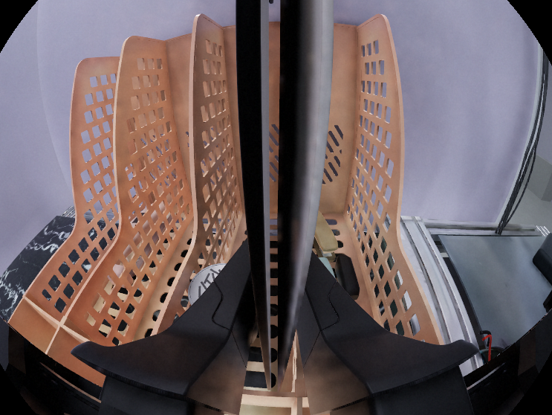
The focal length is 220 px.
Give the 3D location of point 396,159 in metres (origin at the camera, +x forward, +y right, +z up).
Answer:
(0.152, 0.096, 0.038)

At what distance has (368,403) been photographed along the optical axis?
2.6 cm

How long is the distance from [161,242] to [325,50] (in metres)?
0.270

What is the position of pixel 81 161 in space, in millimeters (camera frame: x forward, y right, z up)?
(173, -223, 54)

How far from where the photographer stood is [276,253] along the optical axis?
0.266 meters

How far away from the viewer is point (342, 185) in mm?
304

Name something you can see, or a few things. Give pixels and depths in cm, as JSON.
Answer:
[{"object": "orange storage organizer", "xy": [200, 88], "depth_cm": 15.5}, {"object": "flat black-grey slab", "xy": [310, 109], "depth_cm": 2.5}]

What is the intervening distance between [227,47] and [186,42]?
0.056 m

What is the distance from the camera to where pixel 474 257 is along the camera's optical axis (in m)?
0.232

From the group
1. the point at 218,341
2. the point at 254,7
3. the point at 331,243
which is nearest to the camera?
the point at 254,7

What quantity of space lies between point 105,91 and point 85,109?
4.5 cm

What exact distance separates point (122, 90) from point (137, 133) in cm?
5.0

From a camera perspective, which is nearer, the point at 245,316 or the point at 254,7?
the point at 254,7

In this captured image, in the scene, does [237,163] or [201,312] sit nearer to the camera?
[201,312]

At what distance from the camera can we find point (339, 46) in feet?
0.653

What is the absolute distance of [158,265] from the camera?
0.743 ft

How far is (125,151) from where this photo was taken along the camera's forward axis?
167 millimetres

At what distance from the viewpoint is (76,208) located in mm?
168
